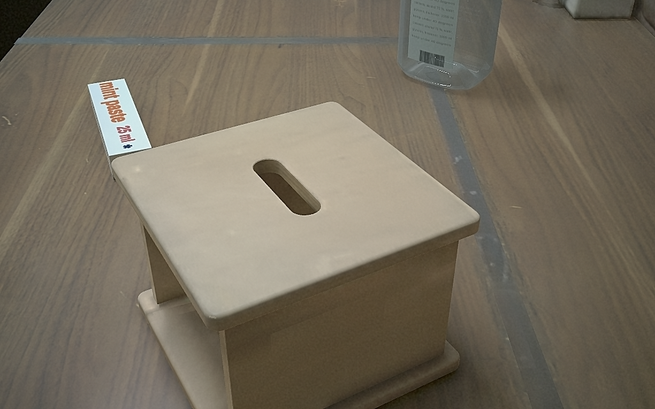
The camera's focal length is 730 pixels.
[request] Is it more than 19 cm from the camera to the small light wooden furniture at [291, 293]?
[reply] yes
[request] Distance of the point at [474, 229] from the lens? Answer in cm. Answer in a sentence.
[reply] From where the picture was taken, the point at [474, 229] is about 36.9 cm away.
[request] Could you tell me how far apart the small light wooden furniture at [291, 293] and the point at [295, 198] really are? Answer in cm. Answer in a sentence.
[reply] The straight-line distance between the small light wooden furniture at [291, 293] and the point at [295, 198] is 15.9 cm.
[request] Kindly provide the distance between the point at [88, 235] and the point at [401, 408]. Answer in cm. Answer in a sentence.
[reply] The 3D distance between the point at [88, 235] and the point at [401, 408] comes to 26.9 cm.
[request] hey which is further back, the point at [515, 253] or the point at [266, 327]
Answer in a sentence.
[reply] Of the point at [515, 253] and the point at [266, 327], the more remote from the camera is the point at [515, 253].
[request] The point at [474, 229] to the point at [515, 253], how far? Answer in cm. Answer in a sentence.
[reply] Going straight from the point at [474, 229] to the point at [515, 253] covers 16.6 cm.
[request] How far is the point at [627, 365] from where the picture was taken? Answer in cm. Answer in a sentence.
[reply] The camera sees the point at [627, 365] at a depth of 43.5 cm.
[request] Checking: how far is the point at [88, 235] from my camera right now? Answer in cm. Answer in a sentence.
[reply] The camera sees the point at [88, 235] at a depth of 53.9 cm.
